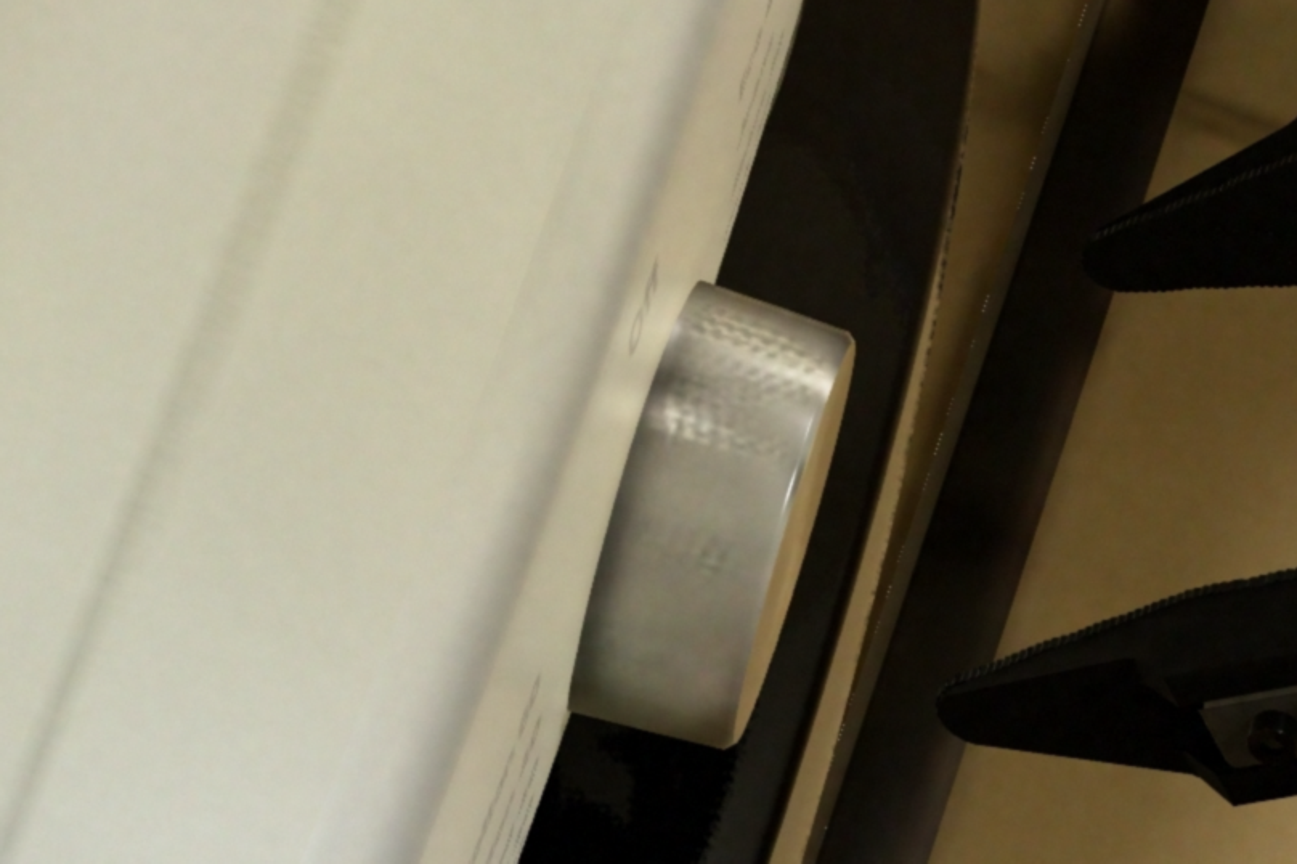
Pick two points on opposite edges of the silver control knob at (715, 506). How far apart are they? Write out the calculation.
Actual size ~ 5.2 cm
Opposite edges: (651, 732), (773, 305)
Size in pixels = sqrt((773 - 651)**2 + (732 - 305)**2) = 444 px
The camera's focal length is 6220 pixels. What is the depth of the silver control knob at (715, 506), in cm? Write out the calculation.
Distance from the camera = focal length * actual size / size in pixels = 6220 * 5.2 / 444 = 72.8 cm
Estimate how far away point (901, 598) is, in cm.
155.1
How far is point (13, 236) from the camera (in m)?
0.67
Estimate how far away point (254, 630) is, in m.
0.65
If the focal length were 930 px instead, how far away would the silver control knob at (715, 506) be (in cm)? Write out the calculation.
Distance from the camera = focal length * actual size / size in pixels = 930 * 5.2 / 444 = 10.9 cm
